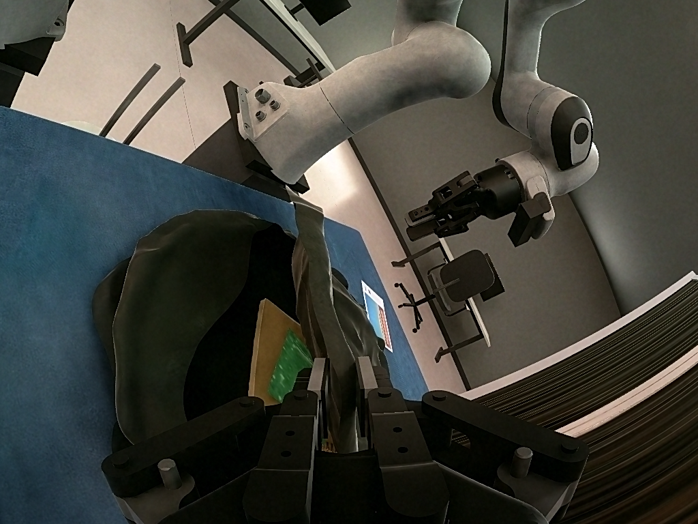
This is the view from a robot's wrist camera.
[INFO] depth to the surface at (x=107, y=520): 0.110 m
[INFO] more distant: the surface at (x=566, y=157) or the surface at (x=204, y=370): the surface at (x=566, y=157)
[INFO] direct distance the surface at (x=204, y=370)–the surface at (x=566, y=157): 0.498 m
